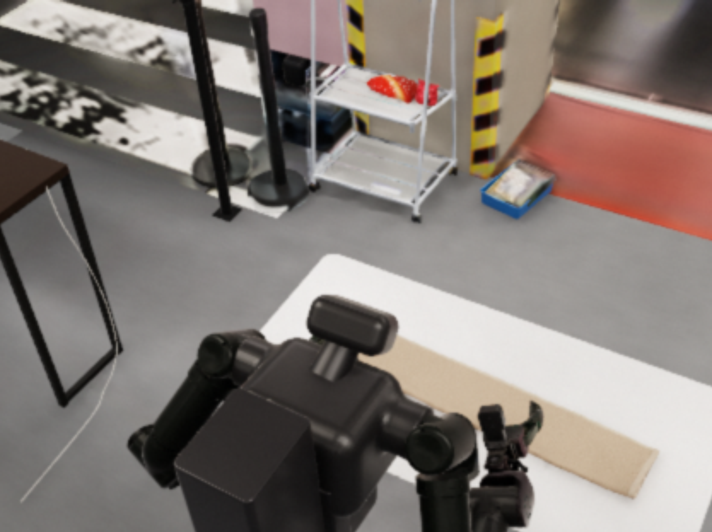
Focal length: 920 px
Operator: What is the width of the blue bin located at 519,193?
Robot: The real width of the blue bin located at 519,193 is about 0.27 m.
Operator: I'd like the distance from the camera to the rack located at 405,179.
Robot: The camera is separated from the rack located at 405,179 by 4.19 m.
